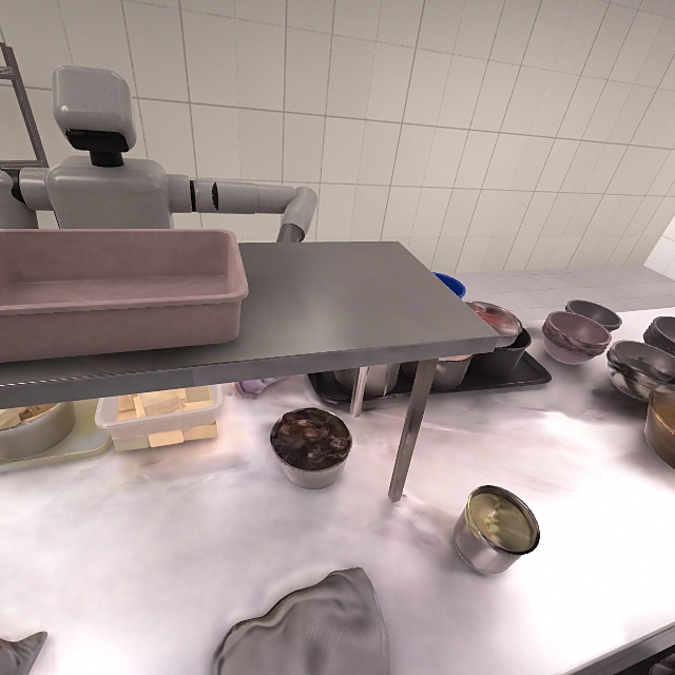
Query: Of the pink tray at (150, 292) and the clear plastic tub at (118, 432), is the latter farther from the camera? Answer yes or no.
Result: yes
Query: What's the distance from my viewpoint to the steel container at (487, 556)?
Result: The distance between the camera and the steel container at (487, 556) comes out to 664mm.
Query: Quick one: depth of the black tray at (524, 371)?
Result: The z-distance from the camera to the black tray at (524, 371) is 1222mm.
Query: What's the length of the vector from the black tray at (524, 371) to the steel container at (487, 556)?
Result: The actual distance between the black tray at (524, 371) and the steel container at (487, 556) is close to 710mm.
Query: does the spot at (416, 467) sit further than 2000mm away from the lens
Answer yes or no.
Result: no
Query: Compute the depth of the large steel bowl at (32, 431) in camera coordinates.
Result: The large steel bowl at (32, 431) sits 720mm from the camera.
